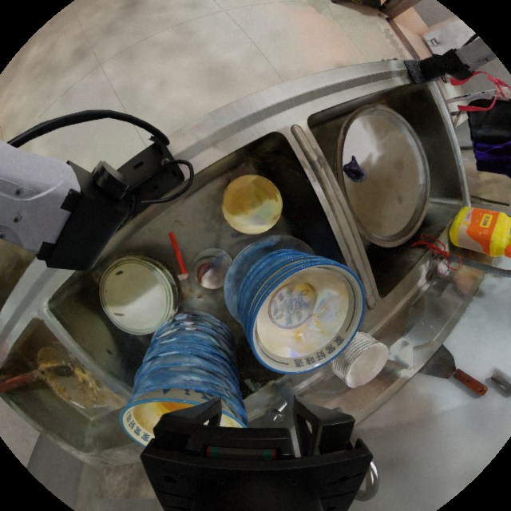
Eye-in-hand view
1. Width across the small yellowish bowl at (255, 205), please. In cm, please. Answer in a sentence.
That'd be about 11.4 centimetres.
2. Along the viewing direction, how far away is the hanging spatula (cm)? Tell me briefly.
Somewhere near 30.6 centimetres.
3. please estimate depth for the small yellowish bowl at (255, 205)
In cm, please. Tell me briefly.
43.6 centimetres.
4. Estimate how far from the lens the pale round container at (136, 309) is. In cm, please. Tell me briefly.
Close to 43.5 centimetres.
